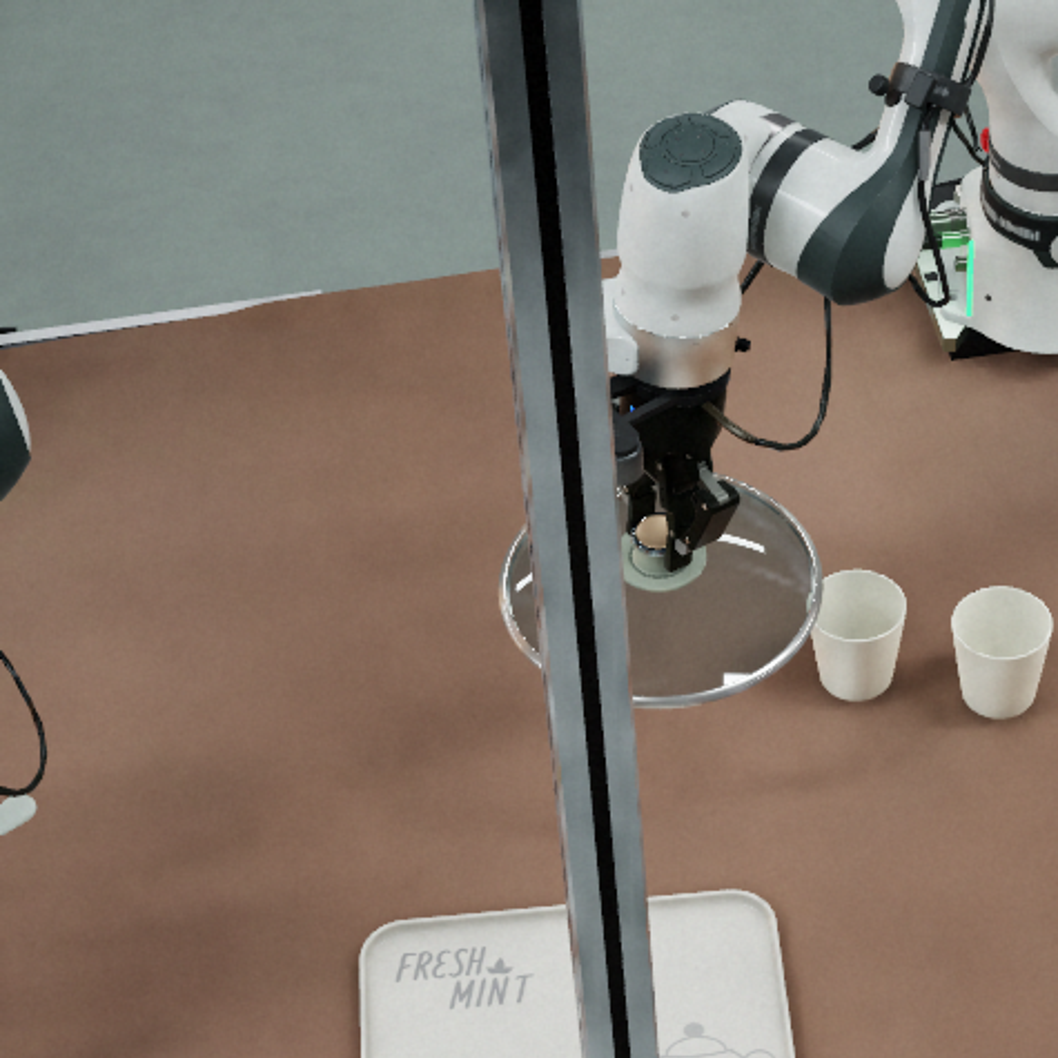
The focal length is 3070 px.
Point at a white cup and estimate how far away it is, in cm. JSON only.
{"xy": [872, 613], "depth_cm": 242.6}
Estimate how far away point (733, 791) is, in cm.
235.6
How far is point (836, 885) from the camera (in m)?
2.29
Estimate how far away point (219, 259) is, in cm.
400.0
